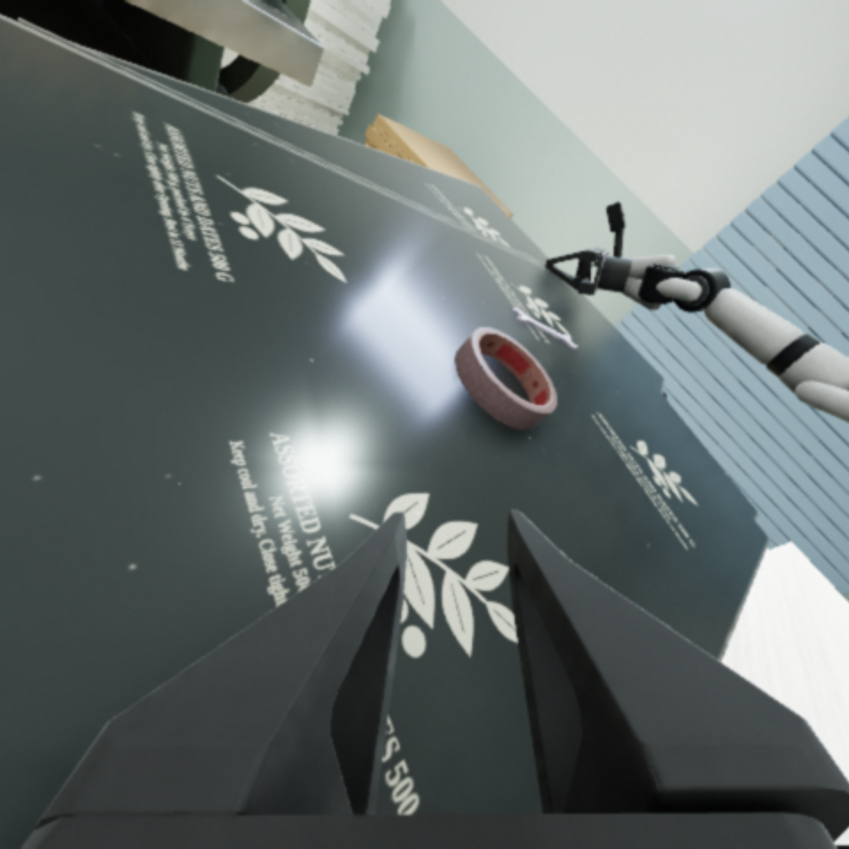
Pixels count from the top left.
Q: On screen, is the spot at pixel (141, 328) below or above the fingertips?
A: Above.
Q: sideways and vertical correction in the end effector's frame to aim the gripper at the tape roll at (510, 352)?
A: Right: 50 mm, down: 28 mm.
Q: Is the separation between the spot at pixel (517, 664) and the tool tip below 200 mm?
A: Yep.
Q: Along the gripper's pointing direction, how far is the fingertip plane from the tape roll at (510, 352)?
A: 273 mm.
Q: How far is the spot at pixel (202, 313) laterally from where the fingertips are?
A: Left: 132 mm.
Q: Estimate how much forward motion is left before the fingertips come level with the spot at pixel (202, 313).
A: 119 mm.
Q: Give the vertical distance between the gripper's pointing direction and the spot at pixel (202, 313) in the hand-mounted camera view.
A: Up: 38 mm.
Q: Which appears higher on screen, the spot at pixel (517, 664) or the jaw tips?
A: The jaw tips.
